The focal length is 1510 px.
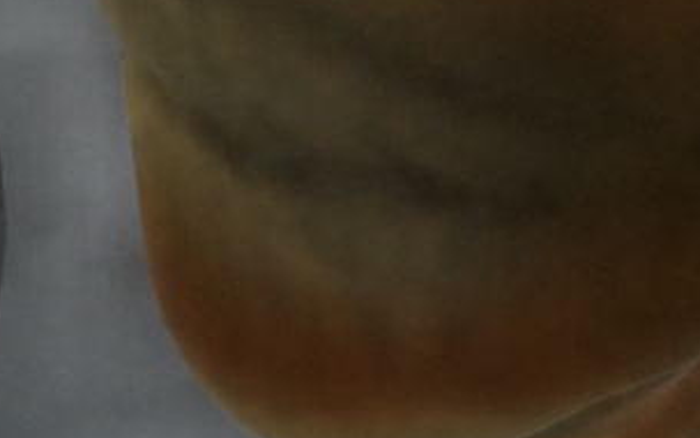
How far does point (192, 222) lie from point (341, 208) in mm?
15

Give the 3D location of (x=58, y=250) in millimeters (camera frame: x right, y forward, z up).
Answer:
(-28, 143, -3)

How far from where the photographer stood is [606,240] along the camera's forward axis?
9.4 cm

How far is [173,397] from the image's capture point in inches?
5.99

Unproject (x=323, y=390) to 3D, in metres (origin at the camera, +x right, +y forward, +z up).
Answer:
(-0.002, 0.104, -0.012)

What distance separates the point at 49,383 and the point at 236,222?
56mm

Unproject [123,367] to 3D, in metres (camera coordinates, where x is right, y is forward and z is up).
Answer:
(-0.022, 0.150, -0.015)

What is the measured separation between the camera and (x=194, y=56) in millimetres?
93

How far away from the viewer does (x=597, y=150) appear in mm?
89

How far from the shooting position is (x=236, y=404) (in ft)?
0.367

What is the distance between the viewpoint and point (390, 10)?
0.082m

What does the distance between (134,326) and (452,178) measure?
0.211ft

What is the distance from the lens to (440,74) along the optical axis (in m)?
0.085

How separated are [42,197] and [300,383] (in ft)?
0.148

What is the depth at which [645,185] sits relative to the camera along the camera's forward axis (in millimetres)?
92

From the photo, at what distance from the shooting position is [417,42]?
0.083 m

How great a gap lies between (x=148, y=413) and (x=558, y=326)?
67mm
